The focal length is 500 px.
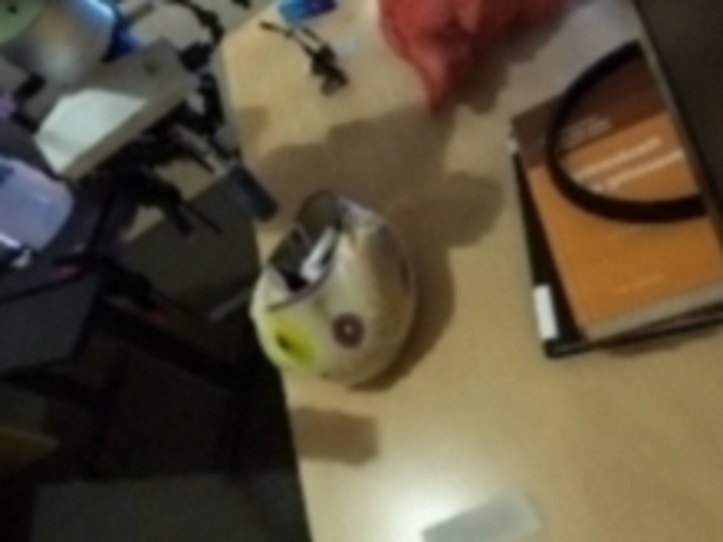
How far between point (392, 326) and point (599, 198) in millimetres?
210

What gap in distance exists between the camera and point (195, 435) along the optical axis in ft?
5.472

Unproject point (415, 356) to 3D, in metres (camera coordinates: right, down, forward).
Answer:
(0.067, 0.099, 0.491)

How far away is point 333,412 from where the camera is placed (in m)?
0.507

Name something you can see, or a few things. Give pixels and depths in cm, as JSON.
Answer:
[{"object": "patterned bag", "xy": [333, 343], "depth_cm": 45.6}, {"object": "orange book", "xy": [612, 271], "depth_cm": 36.0}]

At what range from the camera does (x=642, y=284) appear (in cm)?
34.2

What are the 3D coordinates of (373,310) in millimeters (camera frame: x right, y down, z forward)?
(22, 48, 457)

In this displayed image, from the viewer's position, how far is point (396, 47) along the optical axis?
75.9 cm

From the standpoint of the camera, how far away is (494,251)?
51.1 cm

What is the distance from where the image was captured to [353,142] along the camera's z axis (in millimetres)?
745

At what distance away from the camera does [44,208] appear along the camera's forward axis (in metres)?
0.953

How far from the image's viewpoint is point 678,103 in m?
0.287
